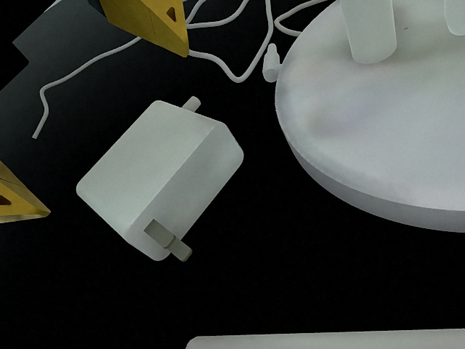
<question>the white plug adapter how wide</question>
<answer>0.064 m</answer>
